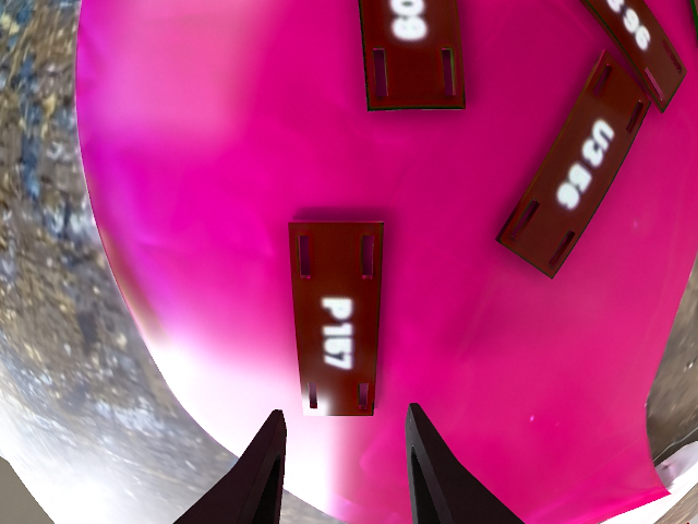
Tell me the distance from the viewpoint to the spot at (79, 62). Answer: About 3.3 inches.
From the camera's point of view, which is nearer: the spot at (249, 169) or the spot at (347, 460)? Answer: The spot at (249, 169).
How far off is the spot at (250, 213) from whoever took this picture? Answer: About 4.1 inches.
How far is the spot at (94, 138) from me, looking through this camera? Answer: About 3.7 inches.
Pick the farther one: the spot at (360, 492) or the spot at (378, 263). Answer: The spot at (360, 492).
Estimate the distance that separates the spot at (360, 492) and the spot at (79, 62). Answer: About 9.3 inches.
